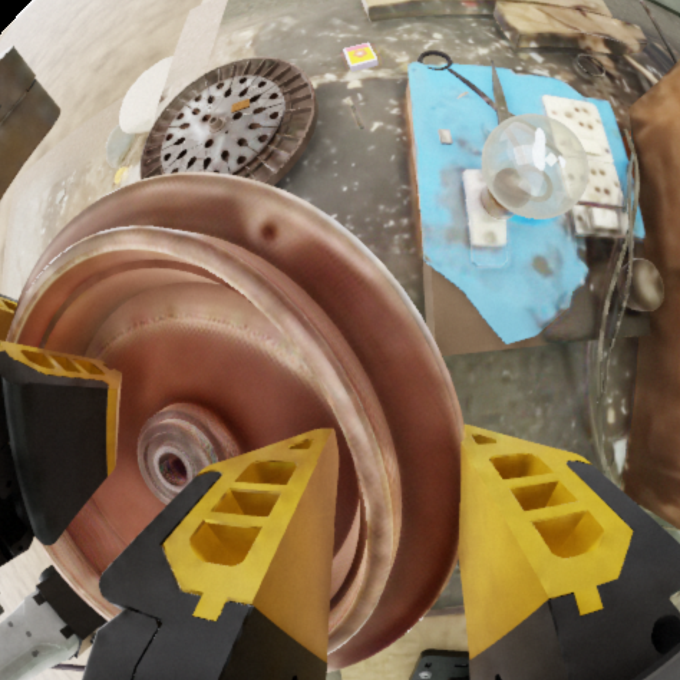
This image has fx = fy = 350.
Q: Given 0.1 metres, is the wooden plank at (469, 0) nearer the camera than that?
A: no
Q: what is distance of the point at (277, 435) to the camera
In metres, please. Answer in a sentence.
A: From the lens, the point at (277, 435) is about 0.107 metres away.
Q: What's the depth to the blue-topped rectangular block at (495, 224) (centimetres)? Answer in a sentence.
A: The blue-topped rectangular block at (495, 224) has a depth from the camera of 20.2 centimetres.
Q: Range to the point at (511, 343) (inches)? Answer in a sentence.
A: From the lens, the point at (511, 343) is about 8.2 inches away.
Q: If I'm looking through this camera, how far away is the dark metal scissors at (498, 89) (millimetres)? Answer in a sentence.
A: Relative to the camera, the dark metal scissors at (498, 89) sits at a depth of 206 millimetres.
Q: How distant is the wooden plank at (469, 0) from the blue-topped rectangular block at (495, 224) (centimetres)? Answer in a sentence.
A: The vector from the blue-topped rectangular block at (495, 224) to the wooden plank at (469, 0) has a length of 32.2 centimetres.
